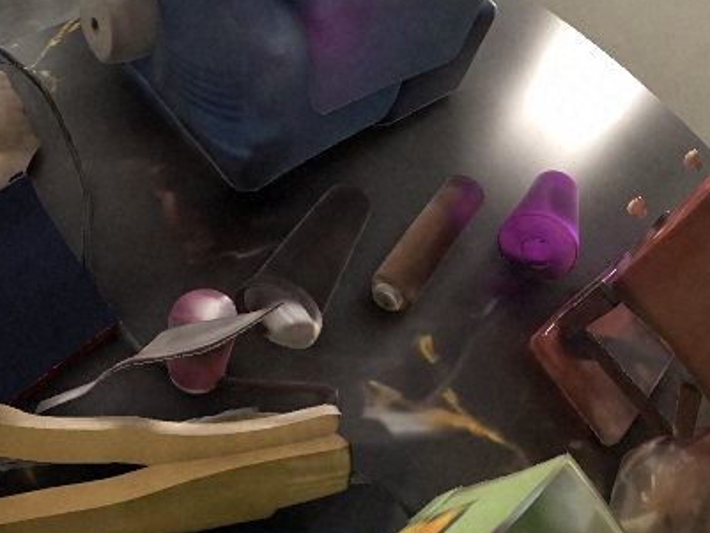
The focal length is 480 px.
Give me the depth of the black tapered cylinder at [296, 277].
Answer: roughly 9.0 in
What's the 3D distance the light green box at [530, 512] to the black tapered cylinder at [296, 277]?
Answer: roughly 5.9 in
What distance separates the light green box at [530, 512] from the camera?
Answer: roughly 6.5 in
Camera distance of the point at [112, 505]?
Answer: roughly 5.2 in
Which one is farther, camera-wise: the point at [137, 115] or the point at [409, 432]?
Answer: the point at [137, 115]
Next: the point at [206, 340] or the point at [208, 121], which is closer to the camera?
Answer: the point at [206, 340]
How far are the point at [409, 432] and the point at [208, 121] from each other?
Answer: roughly 8.3 in
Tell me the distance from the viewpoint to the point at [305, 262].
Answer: roughly 9.4 in
